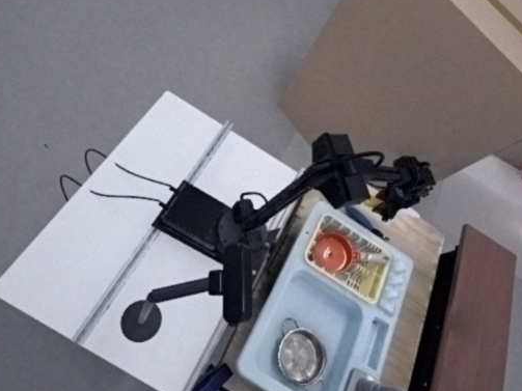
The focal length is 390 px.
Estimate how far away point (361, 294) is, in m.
0.815
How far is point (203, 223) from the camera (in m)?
0.779
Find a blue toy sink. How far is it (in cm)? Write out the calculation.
Position in the image: (345, 330)
Endpoints: (271, 291), (387, 348)
Span in the image = √((387 - 271)² + (348 - 291)²) = 129 px
Physical span ≈ 26.7 cm
Distance from the camera = focal length × physical span / span in the image = 390 × 26.7 / 129 = 80.7 cm
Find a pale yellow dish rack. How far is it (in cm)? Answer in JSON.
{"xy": [373, 290], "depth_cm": 83.7}
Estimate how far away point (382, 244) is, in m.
0.892
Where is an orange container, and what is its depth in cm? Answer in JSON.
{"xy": [339, 254], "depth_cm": 88.1}
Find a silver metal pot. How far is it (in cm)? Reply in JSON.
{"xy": [305, 367], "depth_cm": 77.6}
